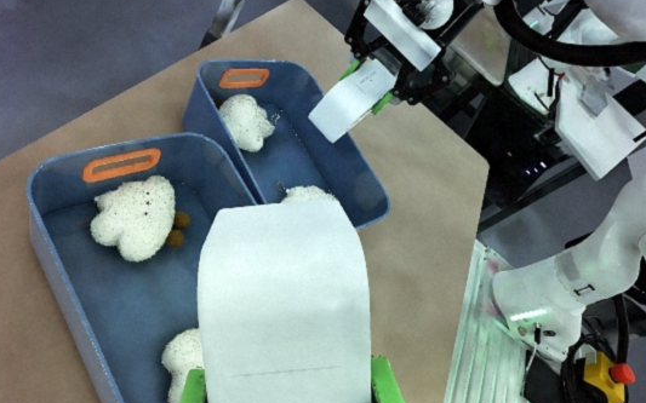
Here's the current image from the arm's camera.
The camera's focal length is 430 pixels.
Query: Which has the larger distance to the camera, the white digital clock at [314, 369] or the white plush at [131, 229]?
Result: The white plush
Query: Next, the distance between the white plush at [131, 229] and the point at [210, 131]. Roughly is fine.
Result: About 17 cm
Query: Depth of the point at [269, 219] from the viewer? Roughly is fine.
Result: About 14 cm
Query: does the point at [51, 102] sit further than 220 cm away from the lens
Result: No
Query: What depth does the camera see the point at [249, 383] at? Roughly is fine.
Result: About 12 cm
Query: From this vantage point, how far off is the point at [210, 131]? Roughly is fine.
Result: About 53 cm
